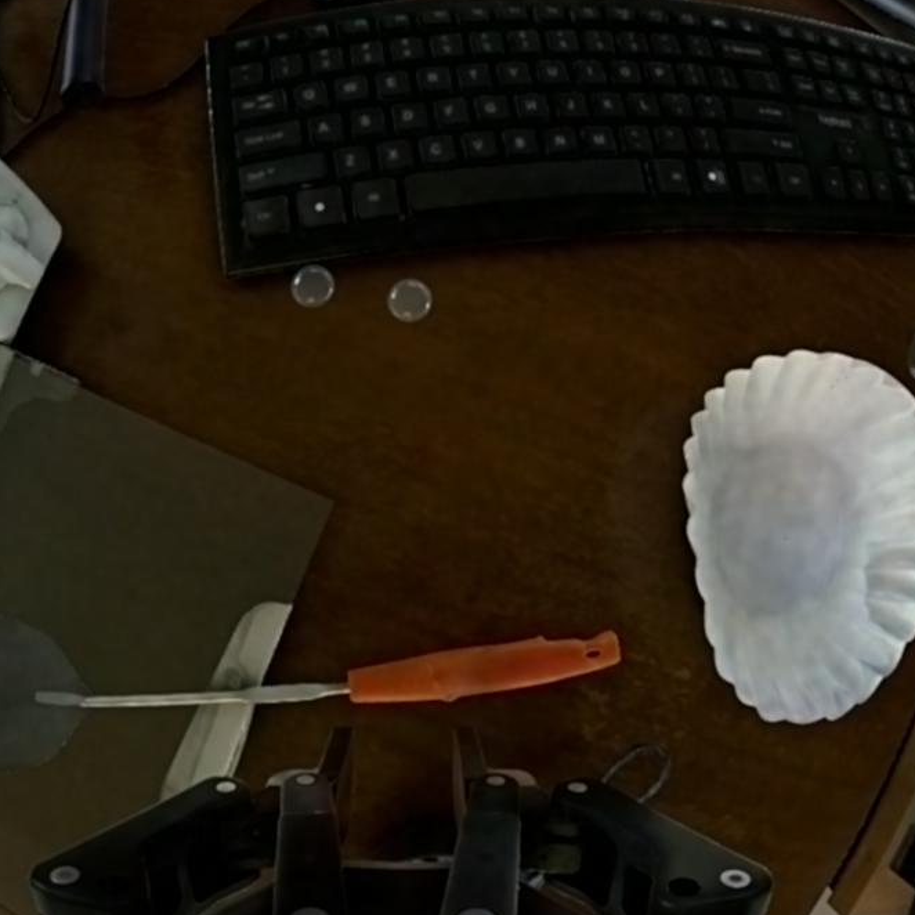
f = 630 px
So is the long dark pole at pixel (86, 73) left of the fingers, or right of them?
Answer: Left.
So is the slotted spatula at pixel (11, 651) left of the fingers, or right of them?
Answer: Left.
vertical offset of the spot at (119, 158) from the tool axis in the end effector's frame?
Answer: 24.9 cm up.
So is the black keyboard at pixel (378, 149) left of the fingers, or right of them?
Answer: Left.
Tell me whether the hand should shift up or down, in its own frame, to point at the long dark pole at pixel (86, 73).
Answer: Up.
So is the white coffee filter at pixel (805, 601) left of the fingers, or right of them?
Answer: Right.
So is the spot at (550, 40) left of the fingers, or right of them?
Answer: Right.
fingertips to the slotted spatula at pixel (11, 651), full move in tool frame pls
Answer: 16.8 cm left, 1.2 cm up, 4.2 cm forward.
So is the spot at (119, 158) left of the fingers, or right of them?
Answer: Left.
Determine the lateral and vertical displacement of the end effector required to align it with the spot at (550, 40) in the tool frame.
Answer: 6.8 cm right, 29.6 cm up.
